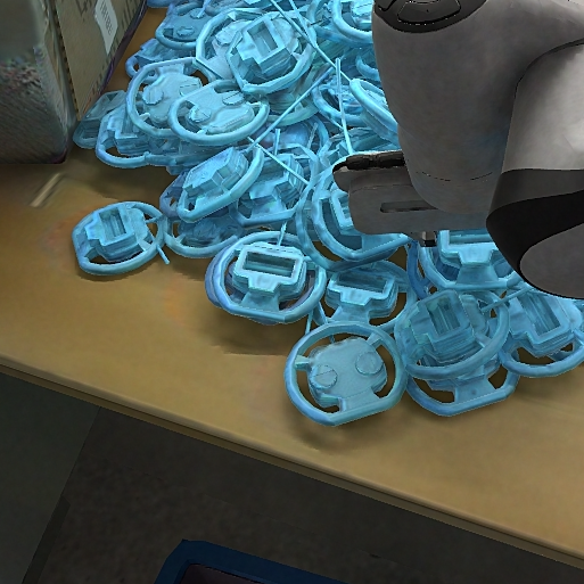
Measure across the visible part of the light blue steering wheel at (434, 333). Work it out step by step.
Actual size ≈ 10.4 cm
Edge pixels: (394, 335), (508, 332)
Apparent size = √((508 - 394)² + (335 - 332)²) = 114 px
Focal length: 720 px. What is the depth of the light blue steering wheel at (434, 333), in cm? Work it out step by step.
Depth = focal length × actual size / apparent size = 720 × 10.4 / 114 = 65.7 cm
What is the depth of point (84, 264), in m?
0.764
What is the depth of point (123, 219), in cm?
78.2
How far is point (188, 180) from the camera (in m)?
0.738
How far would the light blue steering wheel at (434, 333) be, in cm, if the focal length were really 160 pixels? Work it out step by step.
Depth = focal length × actual size / apparent size = 160 × 10.4 / 114 = 14.6 cm
